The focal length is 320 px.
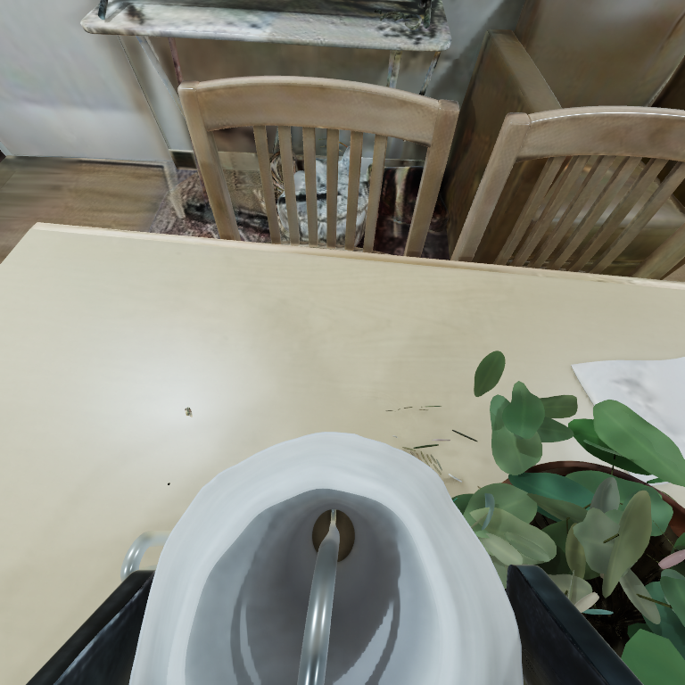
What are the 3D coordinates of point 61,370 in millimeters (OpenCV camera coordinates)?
(-343, 34, 384)

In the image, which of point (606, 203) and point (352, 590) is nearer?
point (352, 590)

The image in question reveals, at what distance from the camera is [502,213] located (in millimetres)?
1010

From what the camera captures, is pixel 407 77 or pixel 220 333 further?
pixel 407 77

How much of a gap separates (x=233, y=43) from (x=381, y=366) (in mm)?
1614

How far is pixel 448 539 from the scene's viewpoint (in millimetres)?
66

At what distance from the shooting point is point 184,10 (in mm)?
1028

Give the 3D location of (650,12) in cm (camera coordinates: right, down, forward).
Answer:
(100.6, -107.9, 102.9)

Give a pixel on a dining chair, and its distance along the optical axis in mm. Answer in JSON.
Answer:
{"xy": [521, 143], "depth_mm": 515}

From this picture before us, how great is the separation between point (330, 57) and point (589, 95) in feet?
3.342

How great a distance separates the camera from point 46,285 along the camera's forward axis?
44.6 cm

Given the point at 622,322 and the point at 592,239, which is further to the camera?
the point at 592,239

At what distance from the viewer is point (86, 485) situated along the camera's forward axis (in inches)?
12.76

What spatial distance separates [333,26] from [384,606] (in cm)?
140.9

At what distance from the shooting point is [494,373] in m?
0.226

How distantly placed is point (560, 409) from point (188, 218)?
1730 millimetres

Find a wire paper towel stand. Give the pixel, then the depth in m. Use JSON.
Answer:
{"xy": [317, 665], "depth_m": 0.057}

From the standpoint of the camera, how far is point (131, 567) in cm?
10.1

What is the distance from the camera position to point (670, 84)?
1156 mm
